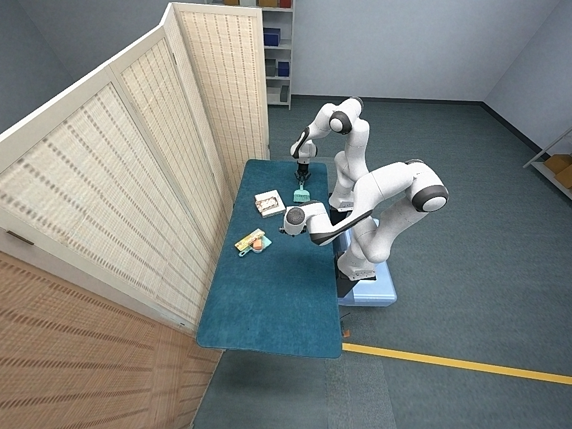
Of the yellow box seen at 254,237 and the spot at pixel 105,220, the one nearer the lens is the spot at pixel 105,220.
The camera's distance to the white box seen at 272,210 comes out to 143.5cm.
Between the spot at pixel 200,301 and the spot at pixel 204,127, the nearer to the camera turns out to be the spot at pixel 200,301.
